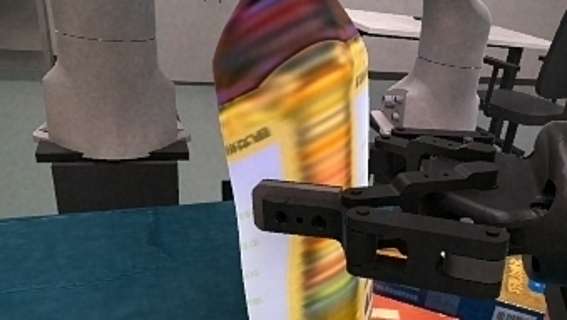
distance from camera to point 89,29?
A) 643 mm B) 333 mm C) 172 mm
A)
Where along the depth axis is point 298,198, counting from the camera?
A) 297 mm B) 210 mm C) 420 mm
B)
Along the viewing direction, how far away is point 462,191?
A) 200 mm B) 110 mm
A)
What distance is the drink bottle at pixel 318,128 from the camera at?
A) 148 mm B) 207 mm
B)
